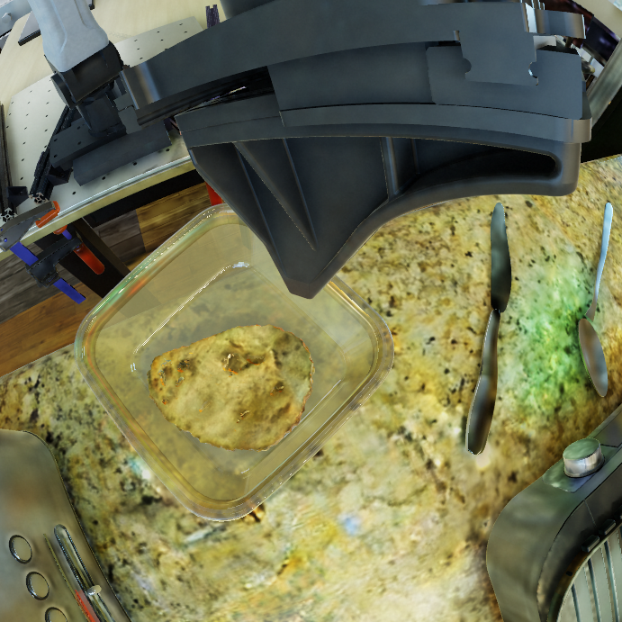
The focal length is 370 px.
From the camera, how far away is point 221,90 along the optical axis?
0.284 ft

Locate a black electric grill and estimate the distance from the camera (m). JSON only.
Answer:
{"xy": [582, 490], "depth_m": 0.176}

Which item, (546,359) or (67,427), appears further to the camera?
(546,359)

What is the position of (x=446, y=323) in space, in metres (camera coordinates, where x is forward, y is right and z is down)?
(0.284, 0.109, 0.009)

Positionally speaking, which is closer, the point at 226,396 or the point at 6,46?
the point at 226,396

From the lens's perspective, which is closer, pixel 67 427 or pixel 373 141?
pixel 373 141

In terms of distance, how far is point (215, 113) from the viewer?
81 mm

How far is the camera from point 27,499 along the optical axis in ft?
0.531

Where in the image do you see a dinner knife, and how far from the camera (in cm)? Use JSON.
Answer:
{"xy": [485, 383], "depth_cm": 25.9}

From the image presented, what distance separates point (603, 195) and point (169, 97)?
49.7 cm

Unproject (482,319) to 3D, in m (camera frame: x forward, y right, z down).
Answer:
(0.286, 0.143, 0.005)

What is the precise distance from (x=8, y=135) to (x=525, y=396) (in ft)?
2.840

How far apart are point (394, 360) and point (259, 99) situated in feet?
0.754

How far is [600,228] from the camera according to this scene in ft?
1.085

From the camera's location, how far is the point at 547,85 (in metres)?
0.032

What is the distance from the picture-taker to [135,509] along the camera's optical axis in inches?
8.86

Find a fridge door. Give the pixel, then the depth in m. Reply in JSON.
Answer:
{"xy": [599, 103], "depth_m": 0.419}

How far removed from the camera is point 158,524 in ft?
0.730

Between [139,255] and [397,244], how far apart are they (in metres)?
1.259

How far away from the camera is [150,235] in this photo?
1346mm

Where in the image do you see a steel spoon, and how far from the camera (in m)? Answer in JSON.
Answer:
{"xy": [588, 335], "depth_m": 0.282}
